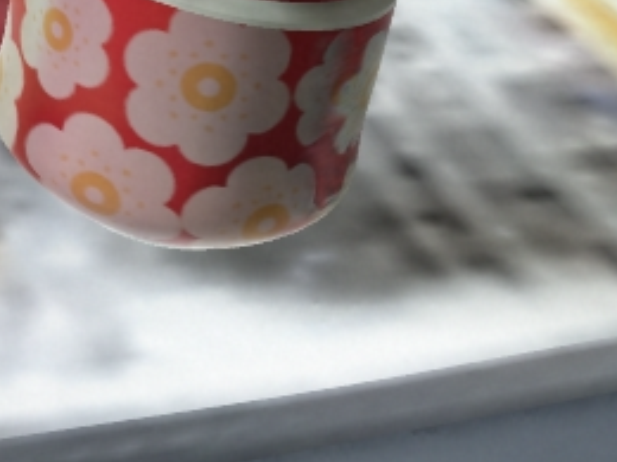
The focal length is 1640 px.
In camera coordinates, the spot at (587, 152) has a depth of 0.52 m.
From the lens, the spot at (32, 133) is about 0.39 m away.
From where the picture was taken, the spot at (250, 290) is about 0.43 m away.
A string stretched from the spot at (250, 290) to the spot at (110, 342) would measure 0.04 m.
Looking through the camera, the spot at (219, 430) is about 0.39 m away.
In this image, the depth of the spot at (307, 302) is roughly 0.43 m.
The spot at (340, 437) is at a depth of 0.41 m.
